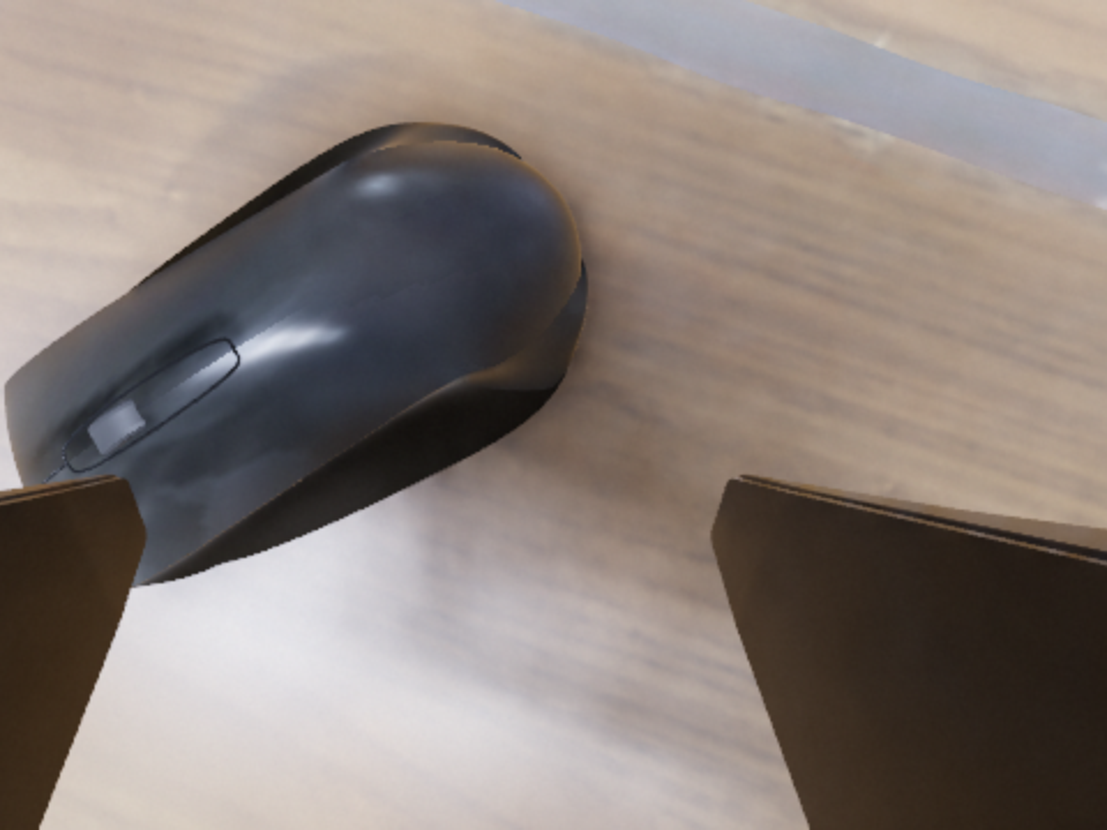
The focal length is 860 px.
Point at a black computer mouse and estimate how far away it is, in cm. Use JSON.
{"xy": [273, 365], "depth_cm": 13.9}
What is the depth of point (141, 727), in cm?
18.1
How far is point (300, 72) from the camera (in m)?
0.18
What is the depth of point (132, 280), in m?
0.18
